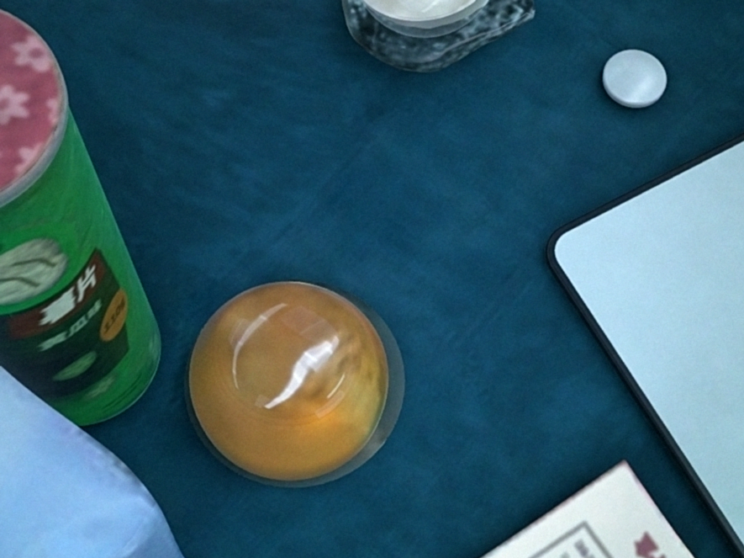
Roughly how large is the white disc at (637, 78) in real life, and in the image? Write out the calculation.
True size ≈ 3.0 cm
Opposite edges: (602, 78), (666, 78)
Apparent size = 666 - 602 = 64 px
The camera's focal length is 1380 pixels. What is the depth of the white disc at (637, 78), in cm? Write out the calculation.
Distance from the camera = focal length × true size / apparent size = 1380 × 3.0 / 64 = 64.7 cm
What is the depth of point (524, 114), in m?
0.644
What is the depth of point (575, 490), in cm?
57.8
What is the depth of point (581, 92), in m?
0.650
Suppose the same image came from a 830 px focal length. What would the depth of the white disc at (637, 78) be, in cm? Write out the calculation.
Distance from the camera = focal length × true size / apparent size = 830 × 3.0 / 64 = 38.9 cm
